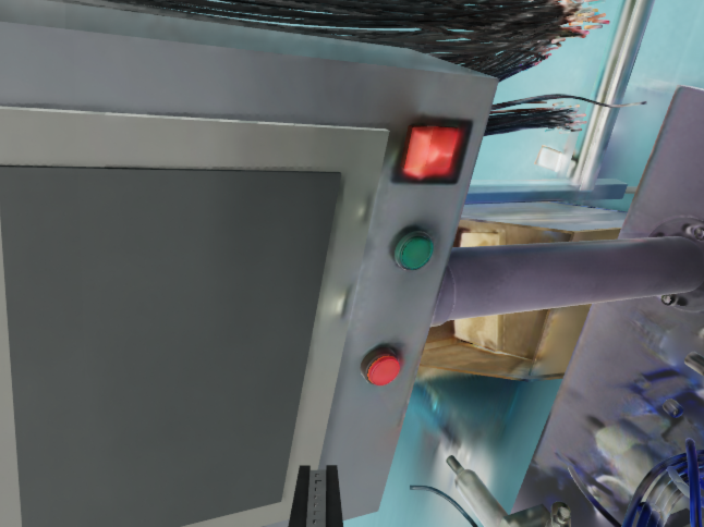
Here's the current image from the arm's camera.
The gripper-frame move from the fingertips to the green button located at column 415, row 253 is 3.9 centimetres to the right, 7.0 centimetres up and 5.0 centimetres forward.
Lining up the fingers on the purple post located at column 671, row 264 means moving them 22.4 centimetres to the right and 4.6 centimetres up.
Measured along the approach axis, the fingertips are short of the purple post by 17.6 centimetres.
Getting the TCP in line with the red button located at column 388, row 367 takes 3.0 centimetres to the right and 1.7 centimetres up.
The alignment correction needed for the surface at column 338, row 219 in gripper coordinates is 0.7 centimetres to the right and 8.6 centimetres up.
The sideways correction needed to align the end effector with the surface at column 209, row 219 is 3.6 centimetres to the left.
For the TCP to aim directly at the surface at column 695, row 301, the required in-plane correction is 25.4 centimetres to the right and 1.7 centimetres up.
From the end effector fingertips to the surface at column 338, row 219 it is 9.1 centimetres.
